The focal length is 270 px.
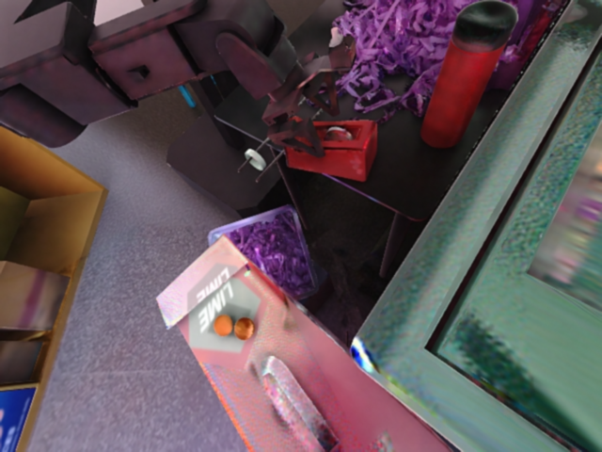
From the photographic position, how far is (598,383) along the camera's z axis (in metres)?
0.162

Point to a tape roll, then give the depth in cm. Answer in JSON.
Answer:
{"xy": [343, 135], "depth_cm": 40.0}

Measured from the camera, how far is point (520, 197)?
22.3 cm

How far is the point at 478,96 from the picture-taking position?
357mm

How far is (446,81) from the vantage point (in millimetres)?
351

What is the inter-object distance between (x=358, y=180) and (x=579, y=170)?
259 millimetres

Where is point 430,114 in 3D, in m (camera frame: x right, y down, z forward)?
(0.196, -0.169, 0.407)

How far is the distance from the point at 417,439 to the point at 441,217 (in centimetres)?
17.8

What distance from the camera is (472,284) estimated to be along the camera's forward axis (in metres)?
0.203

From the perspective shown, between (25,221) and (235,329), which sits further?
(25,221)

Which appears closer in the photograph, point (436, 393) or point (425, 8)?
point (436, 393)

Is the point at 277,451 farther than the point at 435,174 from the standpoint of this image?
No

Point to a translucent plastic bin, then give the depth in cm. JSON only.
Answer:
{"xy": [271, 213], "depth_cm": 85.4}

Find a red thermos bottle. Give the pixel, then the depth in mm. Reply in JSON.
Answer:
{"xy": [451, 103], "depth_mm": 367}

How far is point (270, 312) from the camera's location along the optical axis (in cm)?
27.7

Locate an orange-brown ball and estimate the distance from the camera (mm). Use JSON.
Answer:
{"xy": [242, 330], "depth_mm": 263}

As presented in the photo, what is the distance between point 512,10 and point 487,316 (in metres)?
0.324

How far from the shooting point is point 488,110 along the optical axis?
18.00 inches

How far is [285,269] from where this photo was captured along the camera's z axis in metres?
0.790

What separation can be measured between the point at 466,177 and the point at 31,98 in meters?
0.502

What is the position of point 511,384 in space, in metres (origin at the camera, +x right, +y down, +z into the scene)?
(0.132, 0.100, 0.169)
